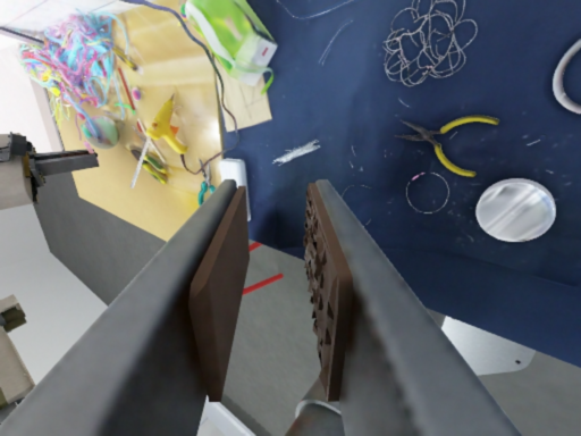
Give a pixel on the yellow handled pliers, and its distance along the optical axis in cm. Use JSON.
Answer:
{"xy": [438, 150], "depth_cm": 40.1}

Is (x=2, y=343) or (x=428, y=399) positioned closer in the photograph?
(x=428, y=399)

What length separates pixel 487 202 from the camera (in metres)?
0.37

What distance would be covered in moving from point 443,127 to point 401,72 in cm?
9.9

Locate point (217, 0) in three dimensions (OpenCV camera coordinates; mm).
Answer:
(-126, -375, 486)

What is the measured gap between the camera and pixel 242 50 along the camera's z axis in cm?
49.2

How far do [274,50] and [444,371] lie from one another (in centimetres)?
58.4

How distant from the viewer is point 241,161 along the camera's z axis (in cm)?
64.4

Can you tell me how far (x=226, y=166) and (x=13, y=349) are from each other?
54.1 cm

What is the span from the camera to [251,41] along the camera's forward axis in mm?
483

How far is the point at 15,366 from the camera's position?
49.9 centimetres

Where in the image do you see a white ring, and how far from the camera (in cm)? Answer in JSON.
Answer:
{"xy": [570, 53], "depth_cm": 29.7}

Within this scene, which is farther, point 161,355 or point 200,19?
point 200,19

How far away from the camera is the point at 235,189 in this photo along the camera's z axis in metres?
0.08

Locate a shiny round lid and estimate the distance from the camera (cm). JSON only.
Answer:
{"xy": [508, 198], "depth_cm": 35.1}

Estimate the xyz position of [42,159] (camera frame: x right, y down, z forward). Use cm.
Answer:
(-41.3, -9.7, 46.9)

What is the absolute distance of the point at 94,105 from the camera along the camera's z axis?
1.02 metres

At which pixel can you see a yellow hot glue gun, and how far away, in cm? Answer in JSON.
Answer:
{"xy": [168, 134], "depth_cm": 72.8}

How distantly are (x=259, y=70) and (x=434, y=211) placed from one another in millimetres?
397

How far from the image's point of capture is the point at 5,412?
439mm

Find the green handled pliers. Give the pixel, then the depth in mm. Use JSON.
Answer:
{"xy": [203, 189], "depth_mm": 765}

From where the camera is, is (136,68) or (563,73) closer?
(563,73)
